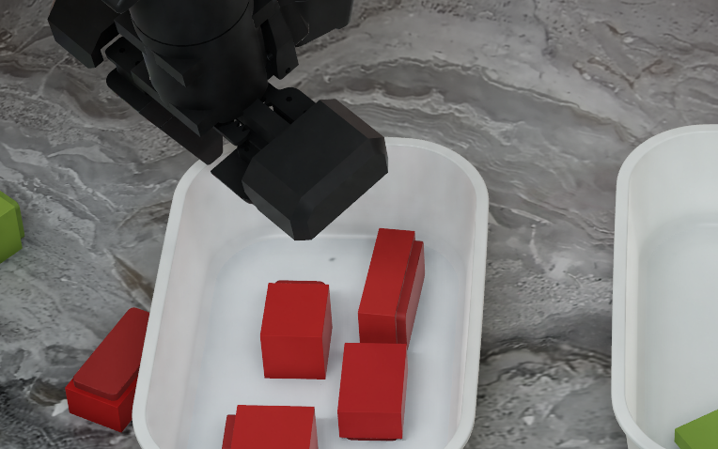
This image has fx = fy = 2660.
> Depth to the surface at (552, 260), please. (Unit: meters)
About 1.43 m.
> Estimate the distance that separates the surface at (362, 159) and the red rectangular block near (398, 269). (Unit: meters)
About 0.15 m.
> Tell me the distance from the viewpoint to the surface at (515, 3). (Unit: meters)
About 1.59 m.
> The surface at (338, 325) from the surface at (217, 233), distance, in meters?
About 0.09 m.
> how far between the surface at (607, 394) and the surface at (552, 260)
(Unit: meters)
About 0.10 m.
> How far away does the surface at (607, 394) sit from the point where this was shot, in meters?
About 1.35 m.
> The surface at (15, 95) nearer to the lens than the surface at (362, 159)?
No.
